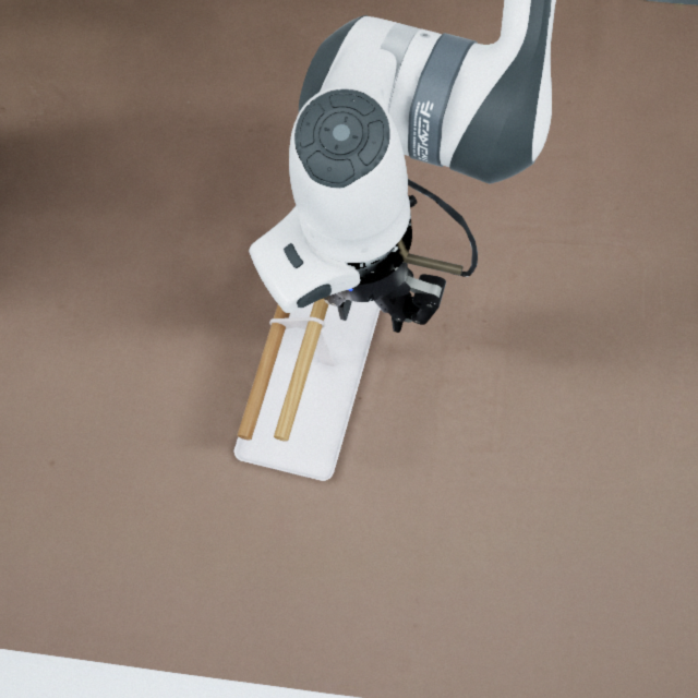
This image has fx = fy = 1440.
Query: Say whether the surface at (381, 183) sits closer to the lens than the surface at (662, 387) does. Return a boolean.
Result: true
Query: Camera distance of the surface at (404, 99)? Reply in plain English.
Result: Maybe 1.07 metres.
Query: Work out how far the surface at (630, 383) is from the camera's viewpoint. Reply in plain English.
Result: The surface at (630, 383) sits about 1.47 metres away.
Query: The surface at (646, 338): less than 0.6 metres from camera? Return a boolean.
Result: false
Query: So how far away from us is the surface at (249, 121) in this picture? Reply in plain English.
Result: Close to 1.61 metres.
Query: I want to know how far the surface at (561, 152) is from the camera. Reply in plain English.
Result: Close to 1.57 metres.
